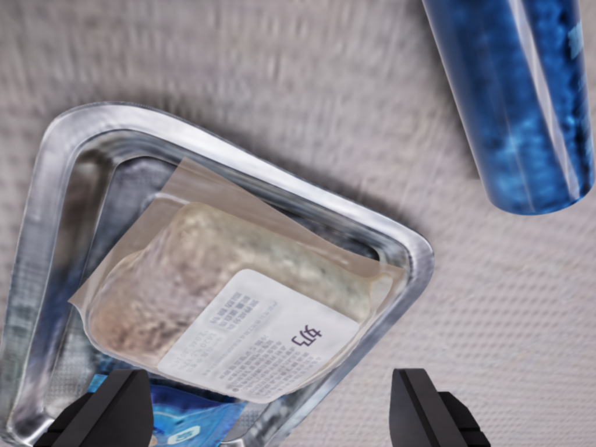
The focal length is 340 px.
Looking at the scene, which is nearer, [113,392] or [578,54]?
[113,392]

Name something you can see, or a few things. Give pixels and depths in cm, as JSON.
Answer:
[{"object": "blue spray bottle", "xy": [543, 128], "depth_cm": 11.8}, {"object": "packaged food", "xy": [192, 278], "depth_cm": 13.1}]

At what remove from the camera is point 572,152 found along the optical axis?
0.407 feet

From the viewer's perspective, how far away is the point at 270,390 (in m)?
0.17

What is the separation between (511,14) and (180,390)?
261 mm

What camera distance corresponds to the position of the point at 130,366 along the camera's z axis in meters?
0.21

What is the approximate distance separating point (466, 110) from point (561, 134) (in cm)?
3.2

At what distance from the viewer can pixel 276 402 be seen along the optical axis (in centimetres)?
25.1

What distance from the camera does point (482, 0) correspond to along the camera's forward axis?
9.8cm

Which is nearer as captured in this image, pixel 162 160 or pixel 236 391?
pixel 162 160

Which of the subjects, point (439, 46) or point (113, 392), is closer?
point (113, 392)

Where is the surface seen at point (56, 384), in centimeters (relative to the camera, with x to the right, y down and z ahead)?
(-15.2, 10.1, 21.5)

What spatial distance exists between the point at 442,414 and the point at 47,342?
204 millimetres

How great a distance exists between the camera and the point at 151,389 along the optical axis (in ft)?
0.71

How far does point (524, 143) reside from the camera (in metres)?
0.12

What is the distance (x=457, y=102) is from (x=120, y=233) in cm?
15.8

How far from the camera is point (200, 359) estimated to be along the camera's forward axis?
155mm

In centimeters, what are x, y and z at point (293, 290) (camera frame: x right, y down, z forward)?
(-0.2, 2.8, 14.2)
